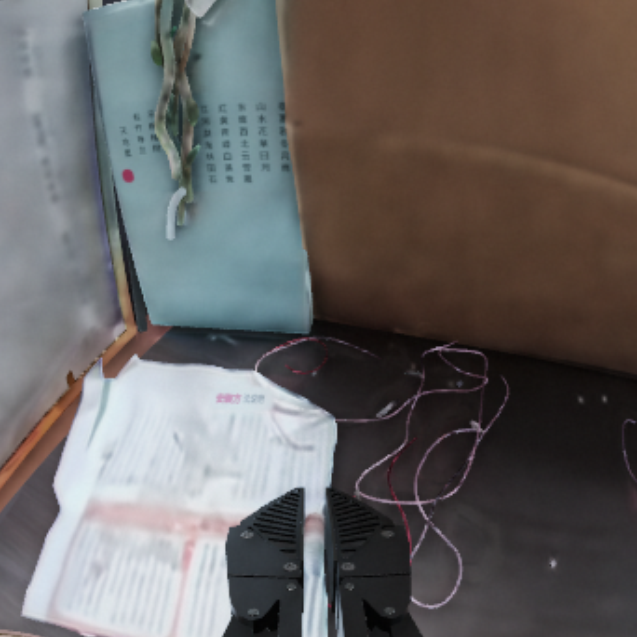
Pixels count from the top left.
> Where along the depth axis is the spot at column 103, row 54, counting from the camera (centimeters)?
The depth is 21.3 cm.
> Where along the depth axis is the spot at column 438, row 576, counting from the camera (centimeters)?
The depth is 17.7 cm.
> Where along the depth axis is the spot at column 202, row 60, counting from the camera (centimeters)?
The depth is 21.7 cm.
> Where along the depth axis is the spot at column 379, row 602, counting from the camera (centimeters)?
The depth is 9.9 cm.
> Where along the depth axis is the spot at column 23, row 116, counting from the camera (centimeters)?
The depth is 19.2 cm.
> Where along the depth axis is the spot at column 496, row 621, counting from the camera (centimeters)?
The depth is 15.3 cm.
